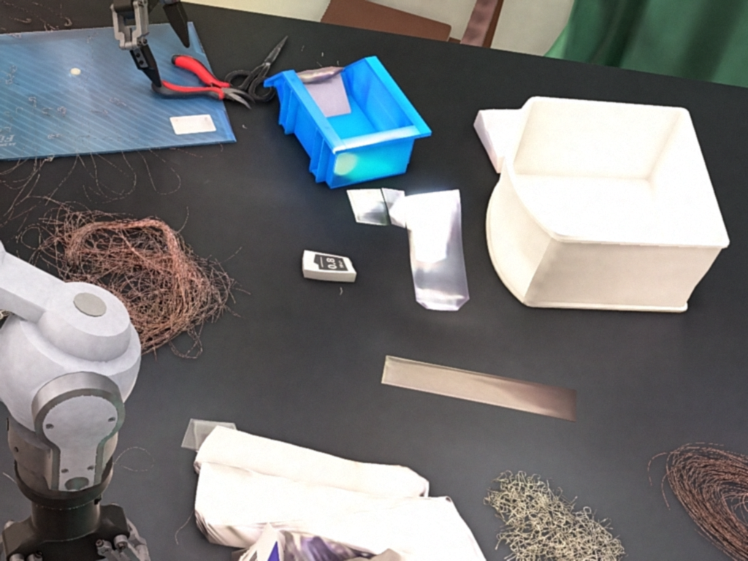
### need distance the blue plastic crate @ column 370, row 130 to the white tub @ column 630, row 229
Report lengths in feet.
1.1 feet.

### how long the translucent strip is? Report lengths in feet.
0.7 feet.

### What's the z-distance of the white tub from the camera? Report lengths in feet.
5.2 feet.

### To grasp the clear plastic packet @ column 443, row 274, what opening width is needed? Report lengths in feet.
0.2 feet.

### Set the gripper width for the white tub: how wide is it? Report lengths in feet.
0.9 feet.

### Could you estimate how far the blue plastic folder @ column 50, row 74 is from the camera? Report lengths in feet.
5.2 feet.

